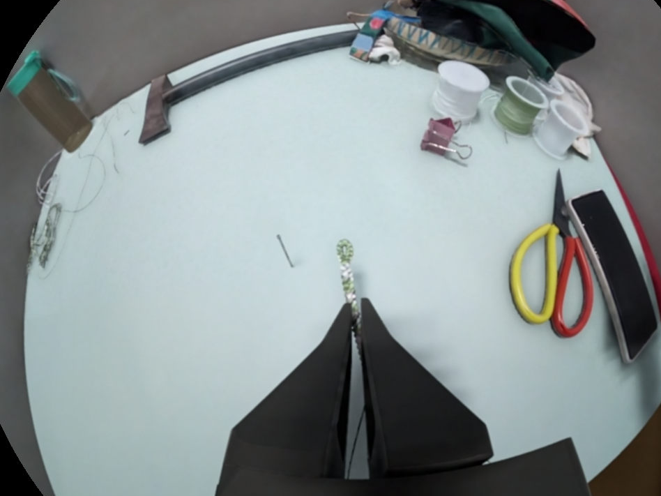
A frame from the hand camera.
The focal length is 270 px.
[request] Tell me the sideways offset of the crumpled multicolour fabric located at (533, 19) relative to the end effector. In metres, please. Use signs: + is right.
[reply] 0.185
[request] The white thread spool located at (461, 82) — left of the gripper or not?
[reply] No.
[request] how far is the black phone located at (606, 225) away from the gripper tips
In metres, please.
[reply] 0.258
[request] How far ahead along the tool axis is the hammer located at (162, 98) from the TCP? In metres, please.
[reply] 0.208
